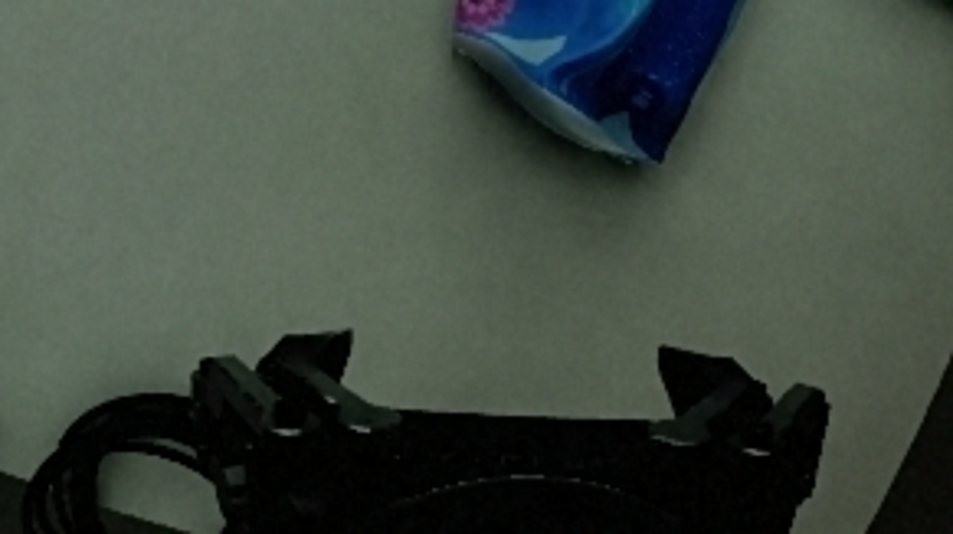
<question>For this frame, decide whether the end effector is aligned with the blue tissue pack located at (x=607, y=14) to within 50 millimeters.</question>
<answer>no</answer>
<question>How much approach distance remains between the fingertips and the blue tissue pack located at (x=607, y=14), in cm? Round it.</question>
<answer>4</answer>
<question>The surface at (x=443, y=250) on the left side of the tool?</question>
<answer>yes</answer>
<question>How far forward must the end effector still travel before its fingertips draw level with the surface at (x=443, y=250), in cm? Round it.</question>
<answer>8</answer>
